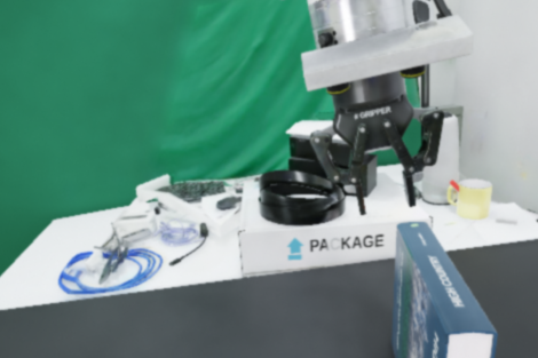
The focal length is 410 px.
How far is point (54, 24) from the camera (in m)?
1.206
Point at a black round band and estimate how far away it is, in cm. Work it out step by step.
Position in the image: (268, 200)
Opposite edges: (258, 198), (345, 198)
Size in the image = 345 - 258 = 87 px
True size ≈ 19.9 cm
Depth = focal length * true size / size in the image = 410 * 19.9 / 87 = 93.8 cm
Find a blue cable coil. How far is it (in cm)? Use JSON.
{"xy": [133, 280], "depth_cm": 92.3}
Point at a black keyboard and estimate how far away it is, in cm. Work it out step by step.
Position in the image: (212, 188)
Opposite edges: (174, 194), (224, 187)
Size in the image = sqrt((224 - 174)^2 + (194 - 187)^2) = 50 px
True size ≈ 16.7 cm
Depth = focal length * true size / size in the image = 410 * 16.7 / 50 = 136.9 cm
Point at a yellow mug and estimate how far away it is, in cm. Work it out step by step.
Position in the image: (472, 189)
Opposite edges: (447, 199), (490, 199)
Size in the image = 490 - 447 = 43 px
True size ≈ 11.5 cm
Depth = focal length * true size / size in the image = 410 * 11.5 / 43 = 109.7 cm
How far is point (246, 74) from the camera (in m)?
1.383
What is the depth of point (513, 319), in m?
0.688
